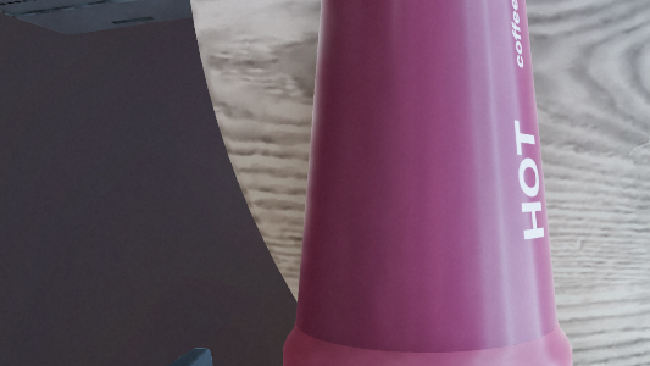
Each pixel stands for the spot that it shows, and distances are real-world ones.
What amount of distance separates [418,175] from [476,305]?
3.5cm

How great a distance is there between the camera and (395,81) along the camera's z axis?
140 millimetres

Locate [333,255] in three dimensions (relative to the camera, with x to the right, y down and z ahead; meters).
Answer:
(0.003, 0.019, 0.147)

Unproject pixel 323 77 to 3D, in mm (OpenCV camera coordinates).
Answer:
(1, -30, 158)

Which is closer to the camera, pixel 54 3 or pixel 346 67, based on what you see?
pixel 346 67

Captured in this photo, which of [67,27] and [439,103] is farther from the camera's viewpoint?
[67,27]

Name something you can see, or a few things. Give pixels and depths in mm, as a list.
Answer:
- pink cup [477,269]: 134 mm

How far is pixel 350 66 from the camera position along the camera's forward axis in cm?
14.9

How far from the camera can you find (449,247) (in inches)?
5.28

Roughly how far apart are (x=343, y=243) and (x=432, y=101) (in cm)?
4.3

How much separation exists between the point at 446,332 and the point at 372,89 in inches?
2.52

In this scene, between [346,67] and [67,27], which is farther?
[67,27]

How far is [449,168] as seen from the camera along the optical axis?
0.446ft

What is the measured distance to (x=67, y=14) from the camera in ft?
3.49

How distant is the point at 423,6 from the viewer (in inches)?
5.53

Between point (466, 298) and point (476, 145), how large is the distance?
38mm

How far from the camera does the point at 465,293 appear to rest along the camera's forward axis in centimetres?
13.3

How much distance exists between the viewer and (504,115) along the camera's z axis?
14.1cm
